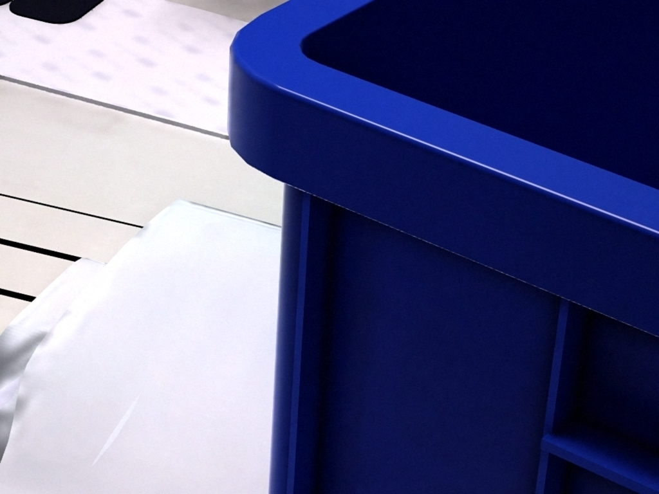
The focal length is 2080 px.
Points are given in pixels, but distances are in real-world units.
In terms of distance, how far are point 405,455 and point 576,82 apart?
186 millimetres

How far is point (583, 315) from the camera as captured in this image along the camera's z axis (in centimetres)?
52.6

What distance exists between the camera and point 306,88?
0.54 meters

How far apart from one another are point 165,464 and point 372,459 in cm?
15.0

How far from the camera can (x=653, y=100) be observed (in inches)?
30.74

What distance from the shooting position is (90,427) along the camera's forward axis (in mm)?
744

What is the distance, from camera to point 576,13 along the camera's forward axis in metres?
0.70

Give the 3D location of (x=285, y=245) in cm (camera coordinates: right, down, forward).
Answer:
(-1.2, 0.0, 58.7)

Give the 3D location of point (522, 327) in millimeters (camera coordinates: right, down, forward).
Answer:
(50, 21, 543)

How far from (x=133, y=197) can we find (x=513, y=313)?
429mm

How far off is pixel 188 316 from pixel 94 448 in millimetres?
89

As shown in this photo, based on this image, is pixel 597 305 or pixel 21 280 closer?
pixel 597 305

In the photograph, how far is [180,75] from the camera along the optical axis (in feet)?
3.44

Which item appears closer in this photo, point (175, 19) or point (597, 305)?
point (597, 305)

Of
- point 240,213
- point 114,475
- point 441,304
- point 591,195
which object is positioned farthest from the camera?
point 240,213

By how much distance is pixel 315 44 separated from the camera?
1.875 ft

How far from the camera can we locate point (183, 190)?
95.5cm

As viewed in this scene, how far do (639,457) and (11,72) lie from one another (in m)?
0.58

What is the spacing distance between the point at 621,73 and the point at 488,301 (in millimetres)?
224

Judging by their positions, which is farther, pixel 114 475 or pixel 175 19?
pixel 175 19

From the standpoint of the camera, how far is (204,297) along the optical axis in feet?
2.68

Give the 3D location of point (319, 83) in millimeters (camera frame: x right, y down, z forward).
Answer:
(-3, -43, 542)

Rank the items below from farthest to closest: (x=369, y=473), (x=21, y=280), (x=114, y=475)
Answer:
(x=21, y=280) → (x=114, y=475) → (x=369, y=473)
